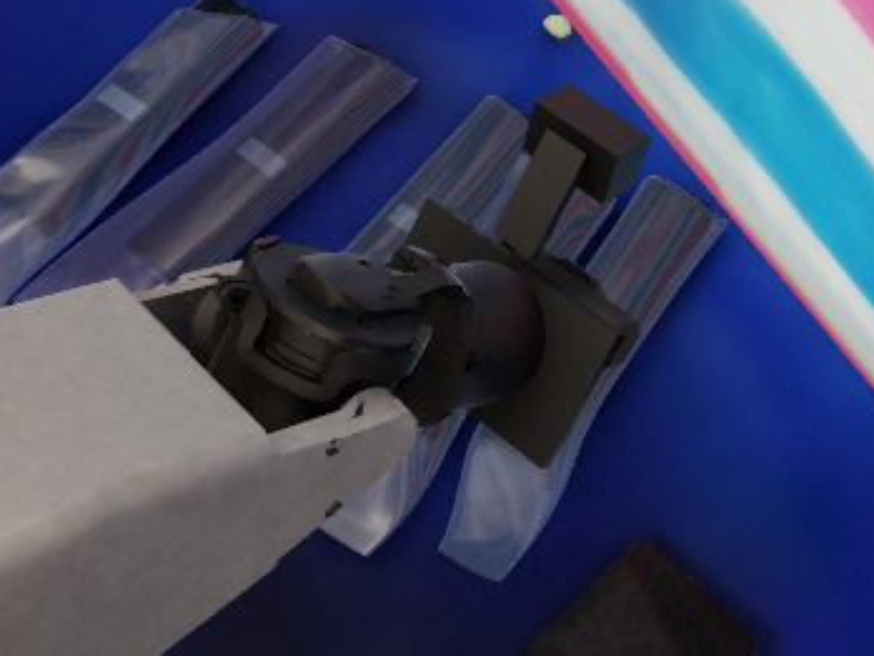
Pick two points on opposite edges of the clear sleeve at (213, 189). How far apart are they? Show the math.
Physical size: about 5.4 cm
Endpoints: (189, 160), (252, 237)
Size in pixels = sqrt((252 - 189)^2 + (237 - 160)^2) = 99 px
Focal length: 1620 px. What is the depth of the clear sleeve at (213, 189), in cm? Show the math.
Depth = focal length * physical size / size in pixels = 1620 * 5.4 / 99 = 88.4 cm
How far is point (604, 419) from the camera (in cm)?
78.4
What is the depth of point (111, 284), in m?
0.52
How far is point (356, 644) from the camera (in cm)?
72.2
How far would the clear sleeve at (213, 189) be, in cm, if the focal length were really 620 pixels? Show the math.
Depth = focal length * physical size / size in pixels = 620 * 5.4 / 99 = 33.8 cm
